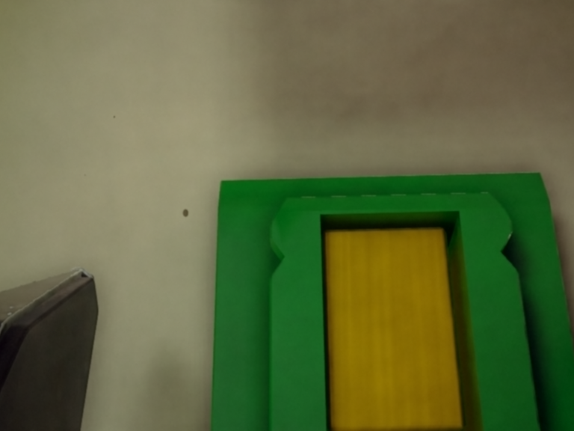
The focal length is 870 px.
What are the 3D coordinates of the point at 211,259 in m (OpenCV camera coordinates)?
(-0.011, 0.006, 0.128)

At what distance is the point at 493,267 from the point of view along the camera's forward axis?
0.104 meters

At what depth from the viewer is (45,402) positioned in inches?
3.33

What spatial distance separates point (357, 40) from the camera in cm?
14.6

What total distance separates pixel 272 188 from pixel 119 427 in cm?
3.8

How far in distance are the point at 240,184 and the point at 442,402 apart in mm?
42

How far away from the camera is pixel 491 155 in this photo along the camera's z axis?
0.441 ft

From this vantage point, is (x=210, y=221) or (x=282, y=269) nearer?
(x=282, y=269)

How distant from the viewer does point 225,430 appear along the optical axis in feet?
0.341

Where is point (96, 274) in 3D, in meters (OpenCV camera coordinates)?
(-0.028, 0.009, 0.128)

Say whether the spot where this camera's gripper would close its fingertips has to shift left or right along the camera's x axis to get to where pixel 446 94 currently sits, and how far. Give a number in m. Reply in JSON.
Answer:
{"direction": "right", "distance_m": 0.018}

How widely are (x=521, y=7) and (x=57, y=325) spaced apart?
98mm

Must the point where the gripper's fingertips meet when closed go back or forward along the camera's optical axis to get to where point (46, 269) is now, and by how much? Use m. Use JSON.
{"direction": "forward", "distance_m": 0.019}

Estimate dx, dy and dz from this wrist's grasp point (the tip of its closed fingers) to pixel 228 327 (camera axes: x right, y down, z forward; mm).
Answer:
(-15, 2, 0)

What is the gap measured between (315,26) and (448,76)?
0.079 feet

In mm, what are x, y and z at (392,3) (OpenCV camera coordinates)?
(18, -36, 149)

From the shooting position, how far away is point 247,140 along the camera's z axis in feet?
0.451

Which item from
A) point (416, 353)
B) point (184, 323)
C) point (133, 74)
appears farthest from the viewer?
point (133, 74)

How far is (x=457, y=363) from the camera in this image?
10.2cm

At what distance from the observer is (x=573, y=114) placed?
13.7cm

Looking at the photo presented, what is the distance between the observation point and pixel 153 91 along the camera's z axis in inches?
5.60

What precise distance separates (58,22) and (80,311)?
2.71 inches

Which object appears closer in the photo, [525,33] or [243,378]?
[243,378]

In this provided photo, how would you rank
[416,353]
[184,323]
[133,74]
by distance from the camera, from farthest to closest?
[133,74]
[184,323]
[416,353]

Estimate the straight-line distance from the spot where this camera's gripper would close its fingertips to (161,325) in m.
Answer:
0.029
